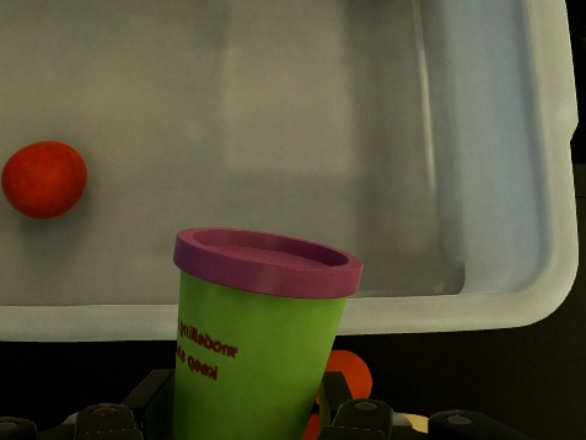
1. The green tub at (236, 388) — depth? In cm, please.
14 centimetres.
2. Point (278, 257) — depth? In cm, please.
17 centimetres.
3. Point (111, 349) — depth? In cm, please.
34 centimetres.
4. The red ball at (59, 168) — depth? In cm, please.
32 centimetres.
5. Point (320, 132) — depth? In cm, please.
37 centimetres.
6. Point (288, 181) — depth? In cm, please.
36 centimetres.
